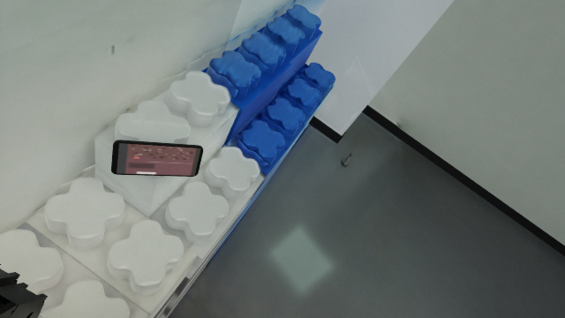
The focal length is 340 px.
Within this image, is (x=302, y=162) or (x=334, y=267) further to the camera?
(x=302, y=162)

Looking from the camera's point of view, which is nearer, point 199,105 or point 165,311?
point 199,105

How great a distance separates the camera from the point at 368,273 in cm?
183.1

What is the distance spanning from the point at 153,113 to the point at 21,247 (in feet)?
1.065

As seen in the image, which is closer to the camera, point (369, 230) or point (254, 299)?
point (254, 299)

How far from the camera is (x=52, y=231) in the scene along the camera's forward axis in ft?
2.173

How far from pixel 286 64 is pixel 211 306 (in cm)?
103.2

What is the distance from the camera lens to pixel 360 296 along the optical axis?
5.673 ft

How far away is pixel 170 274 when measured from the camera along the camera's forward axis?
0.704 metres

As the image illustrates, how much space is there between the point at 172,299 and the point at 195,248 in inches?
14.12

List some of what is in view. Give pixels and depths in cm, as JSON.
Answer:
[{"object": "blue block", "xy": [264, 70], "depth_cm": 96.3}, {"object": "white block", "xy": [197, 200], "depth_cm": 77.6}, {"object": "black phone", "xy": [146, 158], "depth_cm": 62.0}]

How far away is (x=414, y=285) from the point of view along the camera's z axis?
1907mm

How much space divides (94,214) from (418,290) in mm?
1791

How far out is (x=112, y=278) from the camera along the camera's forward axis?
65.7 cm

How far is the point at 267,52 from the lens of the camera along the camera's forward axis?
0.969 metres

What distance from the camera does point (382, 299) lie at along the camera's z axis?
1.769 meters

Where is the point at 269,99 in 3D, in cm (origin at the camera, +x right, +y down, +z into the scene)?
(-4.2, -19.5, 110.6)

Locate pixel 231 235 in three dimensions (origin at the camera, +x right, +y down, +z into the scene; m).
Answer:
(-0.246, 0.371, 1.642)
